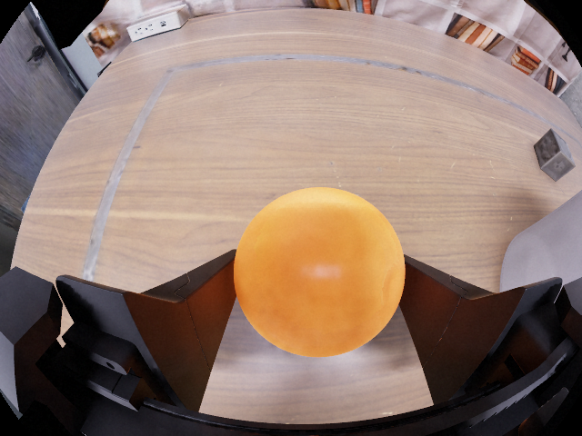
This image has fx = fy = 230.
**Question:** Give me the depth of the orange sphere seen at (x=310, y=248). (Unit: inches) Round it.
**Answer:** 3 inches

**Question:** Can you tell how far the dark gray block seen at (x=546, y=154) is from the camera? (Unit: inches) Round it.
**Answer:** 8 inches

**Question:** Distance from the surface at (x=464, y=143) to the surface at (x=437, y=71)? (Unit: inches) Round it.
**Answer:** 7 inches

